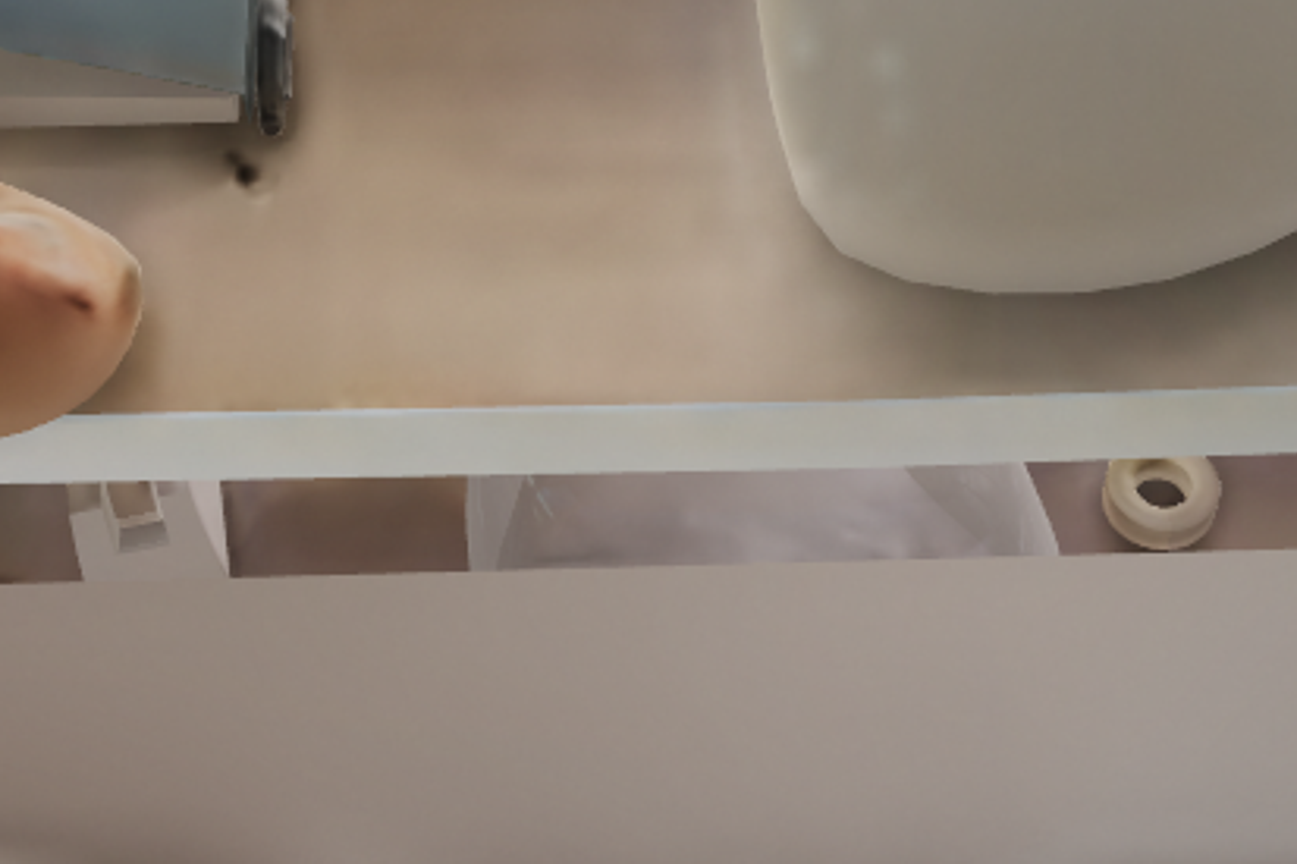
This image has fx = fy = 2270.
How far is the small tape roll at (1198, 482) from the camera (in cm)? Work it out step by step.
Actual size ≈ 5.3 cm
Edge pixels: (1102, 502), (1218, 502)
Size in pixels = 1218 - 1102 = 116 px
Depth = focal length × actual size / size in pixels = 2270 × 5.3 / 116 = 103.7 cm
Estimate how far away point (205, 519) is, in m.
1.010
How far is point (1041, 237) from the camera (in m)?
0.722
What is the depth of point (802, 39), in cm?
71.3
